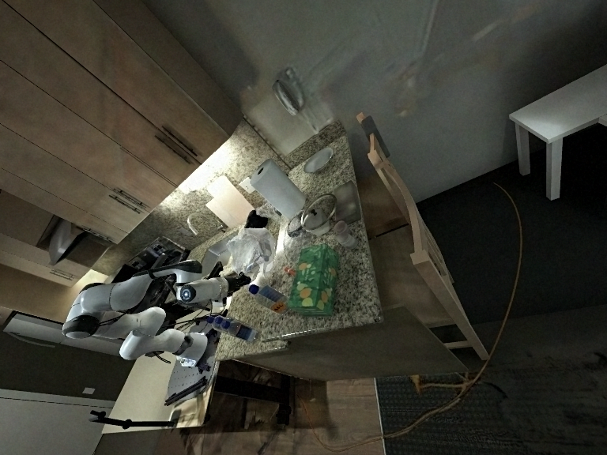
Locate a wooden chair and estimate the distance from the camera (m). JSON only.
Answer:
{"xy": [407, 255], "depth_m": 0.994}

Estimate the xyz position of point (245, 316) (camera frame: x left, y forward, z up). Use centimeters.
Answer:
(31.0, 115.7, -47.4)

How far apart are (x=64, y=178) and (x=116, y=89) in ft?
2.780

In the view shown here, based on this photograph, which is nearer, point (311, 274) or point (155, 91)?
point (311, 274)

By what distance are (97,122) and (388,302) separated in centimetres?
167.8

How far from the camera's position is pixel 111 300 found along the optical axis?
0.821 m

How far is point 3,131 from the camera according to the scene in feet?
3.894

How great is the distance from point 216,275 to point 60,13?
1.173 metres

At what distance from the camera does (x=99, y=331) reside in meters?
0.944

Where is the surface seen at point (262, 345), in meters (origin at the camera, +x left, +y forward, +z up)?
(0.185, 0.965, -0.526)

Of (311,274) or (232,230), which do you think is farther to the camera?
(232,230)

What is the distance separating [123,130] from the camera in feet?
3.763

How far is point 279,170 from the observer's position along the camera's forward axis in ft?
3.621

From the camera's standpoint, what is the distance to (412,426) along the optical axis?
3.727 ft

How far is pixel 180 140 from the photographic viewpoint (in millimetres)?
1169

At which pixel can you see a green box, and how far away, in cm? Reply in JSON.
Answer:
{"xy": [322, 287], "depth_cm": 69.1}

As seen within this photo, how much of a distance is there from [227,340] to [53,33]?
1.519 meters

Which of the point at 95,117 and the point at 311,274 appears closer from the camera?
the point at 311,274

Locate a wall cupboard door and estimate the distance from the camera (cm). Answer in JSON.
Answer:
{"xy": [90, 33], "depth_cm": 86.2}

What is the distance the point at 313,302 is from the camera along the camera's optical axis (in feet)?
2.147
